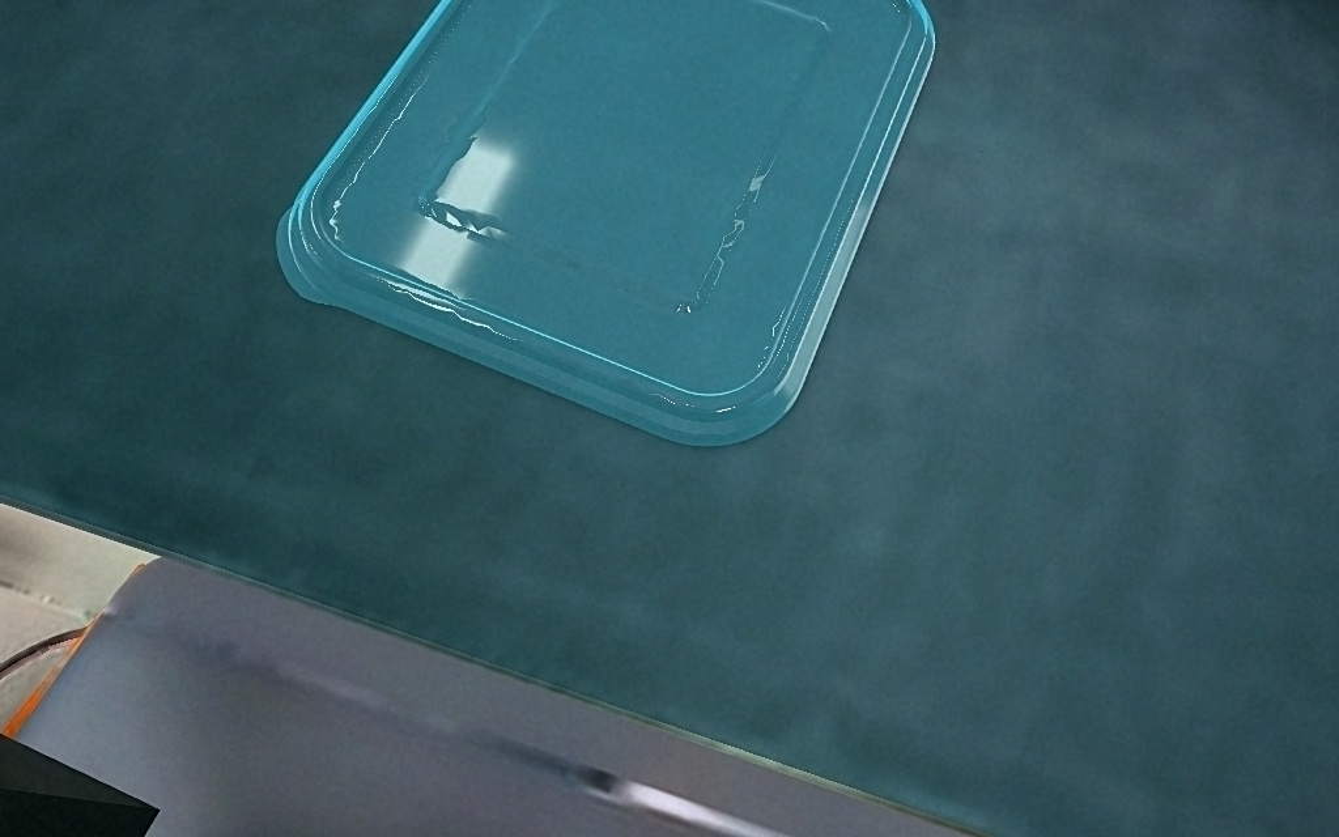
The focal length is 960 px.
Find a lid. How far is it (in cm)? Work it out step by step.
Position in the image: (692, 270)
Opposite edges: (393, 64), (858, 245)
Size in the image = sqrt((858 - 393)^2 + (245 - 64)^2) = 499 px
True size ≈ 11.5 cm
Distance = focal length * true size / size in the image = 960 * 11.5 / 499 = 22.1 cm
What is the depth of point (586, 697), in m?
0.176
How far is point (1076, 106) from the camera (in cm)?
24.4
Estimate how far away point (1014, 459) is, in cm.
20.1
